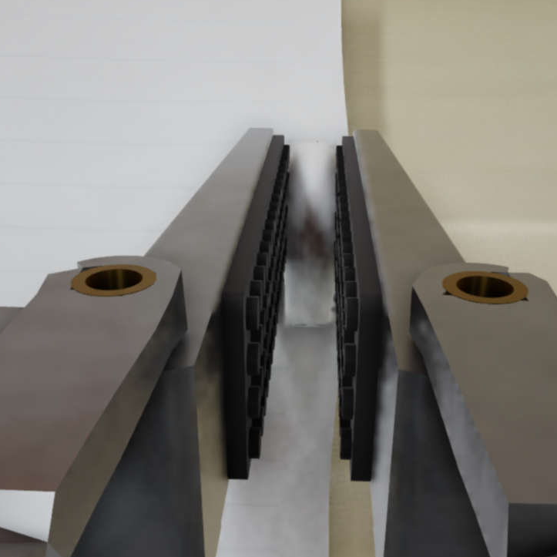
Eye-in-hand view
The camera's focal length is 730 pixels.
(1) The point at 357,397 from the point at 62,489, distance? [millimetres]
Solution: 39 mm
(2) Need depth of the point at 394,171 from the camera. [millimetres]
Solution: 102 mm
(3) Tell me how far it is between the point at 380,21 and the point at 205,291. [millimetres]
Solution: 155 mm
(4) Depth-wise, the point at 380,21 or the point at 357,397: which comes first?
Solution: the point at 357,397
(5) please estimate depth for the point at 320,230
[millimetres]
Solution: 124 mm
(6) Need depth of the point at 205,291 from the camera. [millimetres]
Solution: 62 mm
